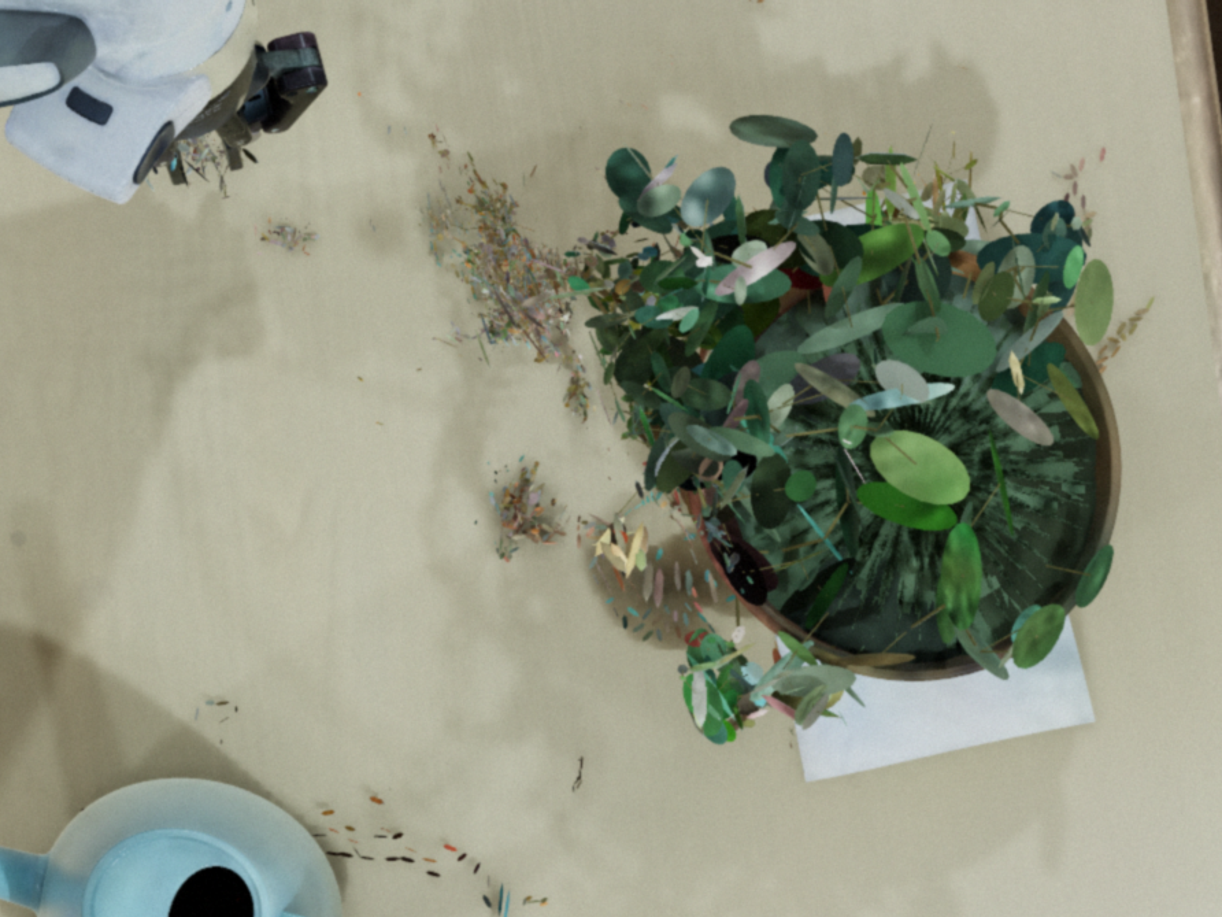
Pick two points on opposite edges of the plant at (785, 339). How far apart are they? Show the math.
True size ≈ 28.9 cm
Opposite edges: (742, 116), (856, 701)
Apparent size = √((856 − 742)² + (701 − 116)²) = 596 px
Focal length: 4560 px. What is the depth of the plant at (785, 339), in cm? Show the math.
Depth = focal length × true size / apparent size = 4560 × 28.9 / 596 = 221.1 cm
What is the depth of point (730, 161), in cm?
229.4
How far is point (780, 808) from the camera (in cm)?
227.7
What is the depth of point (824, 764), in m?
2.277
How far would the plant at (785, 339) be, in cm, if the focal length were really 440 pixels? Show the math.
Depth = focal length × true size / apparent size = 440 × 28.9 / 596 = 21.3 cm
